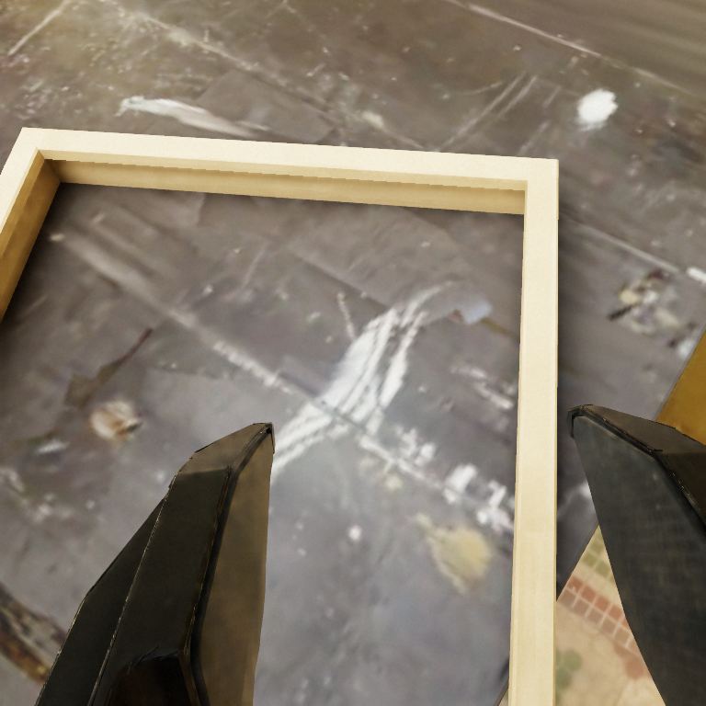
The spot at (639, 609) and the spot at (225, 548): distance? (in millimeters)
From the spot at (639, 609) to the spot at (225, 548) it is 52 mm.
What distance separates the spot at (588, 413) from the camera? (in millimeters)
The spot at (588, 413) lies at roughly 100 mm from the camera.
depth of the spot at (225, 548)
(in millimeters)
The camera is separated from the spot at (225, 548) by 72 mm.
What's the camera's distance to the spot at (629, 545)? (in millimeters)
Measured from the camera, the spot at (629, 545) is 85 mm away.
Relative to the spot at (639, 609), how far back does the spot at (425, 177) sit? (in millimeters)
With the spot at (639, 609) set to zero depth, the spot at (425, 177) sits at 160 mm.
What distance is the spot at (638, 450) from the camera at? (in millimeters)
The z-distance from the camera to the spot at (638, 450) is 81 mm.
